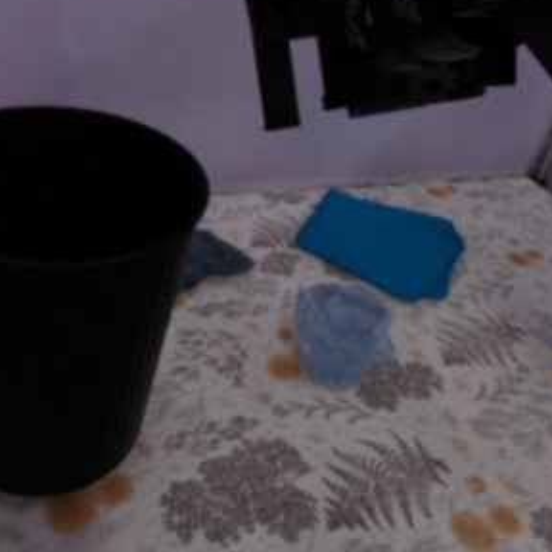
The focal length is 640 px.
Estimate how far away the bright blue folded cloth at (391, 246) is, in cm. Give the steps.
Actual span ≈ 22.1 cm
Edge pixels: (310, 216), (452, 269)
Span in pixels = √((452 − 310)² + (269 − 216)²) = 152 px
Depth = focal length × actual span ÷ span in pixels = 640 × 22.1 ÷ 152 = 93.1 cm
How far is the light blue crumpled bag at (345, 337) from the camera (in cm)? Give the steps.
Actual span ≈ 11.5 cm
Edge pixels: (339, 285), (351, 388)
Span in pixels = √((351 − 339)² + (388 − 285)²) = 104 px
Depth = focal length × actual span ÷ span in pixels = 640 × 11.5 ÷ 104 = 70.8 cm
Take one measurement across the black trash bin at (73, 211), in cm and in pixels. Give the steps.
Actual span ≈ 33.4 cm
Edge pixels: (29, 105), (116, 467)
Span in pixels = √((116 − 29)² + (467 − 105)²) = 372 px
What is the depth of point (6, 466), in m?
0.53
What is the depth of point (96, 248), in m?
0.65
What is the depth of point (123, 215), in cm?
62.9
